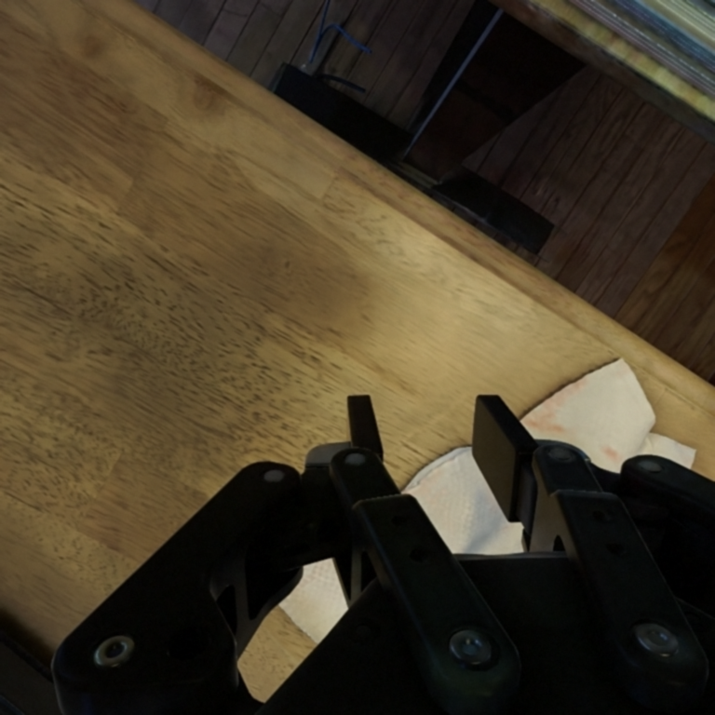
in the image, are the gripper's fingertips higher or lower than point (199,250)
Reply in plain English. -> In the image, the gripper's fingertips appear lower than point (199,250).
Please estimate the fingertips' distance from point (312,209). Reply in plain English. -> 19.6 centimetres in a straight line.
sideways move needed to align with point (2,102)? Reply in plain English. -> My estimate is 20.9 centimetres to the left.
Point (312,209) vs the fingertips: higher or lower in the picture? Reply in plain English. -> In the picture, point (312,209) appears higher than the fingertips.
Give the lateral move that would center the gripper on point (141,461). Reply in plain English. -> 14.8 centimetres to the left or so.
